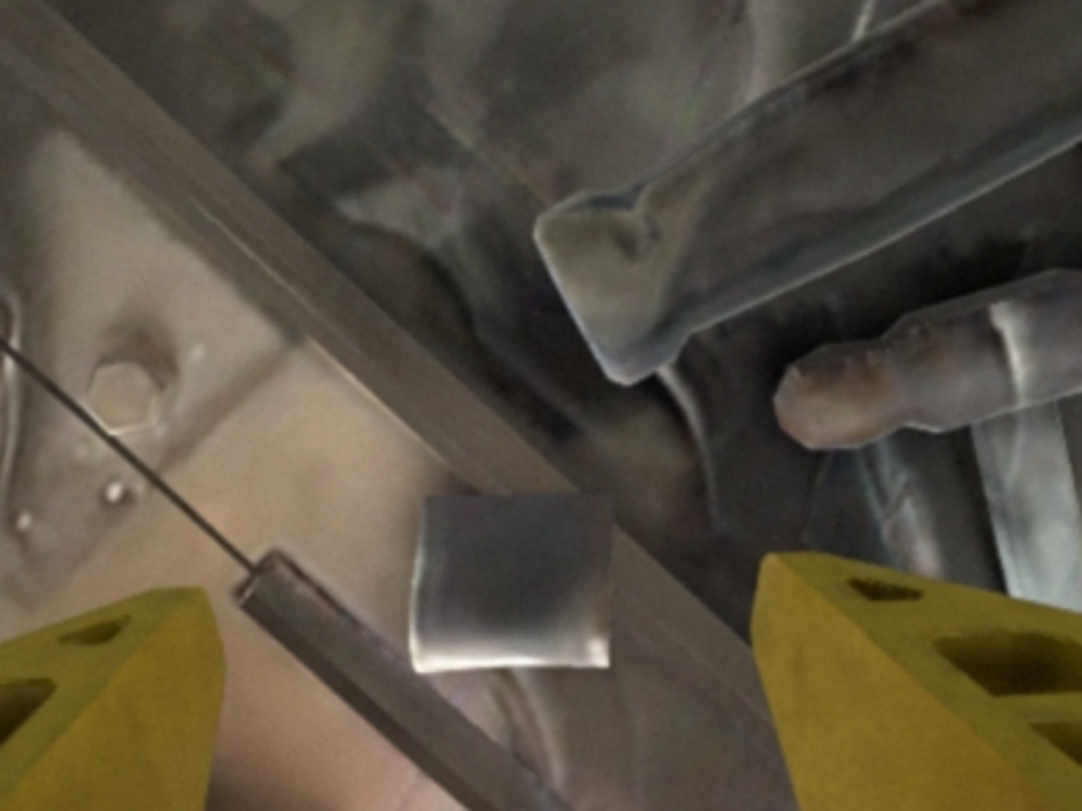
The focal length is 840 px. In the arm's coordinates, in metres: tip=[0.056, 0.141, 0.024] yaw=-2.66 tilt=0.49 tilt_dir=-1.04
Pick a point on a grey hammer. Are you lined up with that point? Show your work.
Grey hammer: at (961, 366)
Going straight down, the gripper lands at: (487, 525)
Error right in the picture ≈ 0.088 m
Error up in the picture ≈ 0.020 m
Picture right, in the arm's axes = (cos(yaw), sin(yaw)) = (cos(-2.66), sin(-2.66)) = (-0.886, -0.463)
Picture up, in the arm's axes = (-sin(yaw), cos(yaw)) = (0.463, -0.886)
Move = error right · picture right + error up · picture up = 0.088 · (-0.886, -0.463) + 0.020 · (0.463, -0.886) = (-0.069, -0.058) m
Goal = tip + move = (0.056, 0.141) + (-0.069, -0.058) = (-0.013, 0.083) m
Distance to move = √((-0.069)² + (-0.058)²) = 0.090 m
Lined up (within 0.02 m)? 0.090 ≥ 0.02, so no
